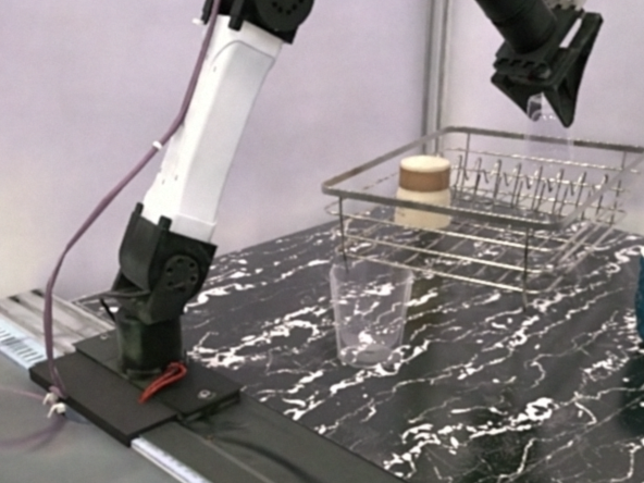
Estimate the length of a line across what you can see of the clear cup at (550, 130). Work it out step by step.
Physical size ≈ 5.4 cm
Opposite edges: (525, 128), (571, 133)
Apparent size = √((571 − 525)² + (133 − 128)²) = 46 px
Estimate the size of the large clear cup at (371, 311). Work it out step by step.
Physical size ≈ 11.6 cm
Opposite edges: (371, 258), (371, 367)
Apparent size = 367 − 258 = 109 px
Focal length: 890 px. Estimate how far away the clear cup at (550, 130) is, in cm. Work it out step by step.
Depth = focal length × physical size / apparent size = 890 × 5.4 / 46 = 104.5 cm
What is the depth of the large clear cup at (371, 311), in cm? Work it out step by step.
Depth = focal length × physical size / apparent size = 890 × 11.6 / 109 = 94.7 cm
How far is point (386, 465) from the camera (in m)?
0.751
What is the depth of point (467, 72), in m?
1.465
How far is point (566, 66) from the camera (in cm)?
98.5
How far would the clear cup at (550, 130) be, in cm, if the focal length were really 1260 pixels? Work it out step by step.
Depth = focal length × physical size / apparent size = 1260 × 5.4 / 46 = 147.9 cm
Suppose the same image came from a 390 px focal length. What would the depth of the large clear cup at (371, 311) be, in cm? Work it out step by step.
Depth = focal length × physical size / apparent size = 390 × 11.6 / 109 = 41.5 cm
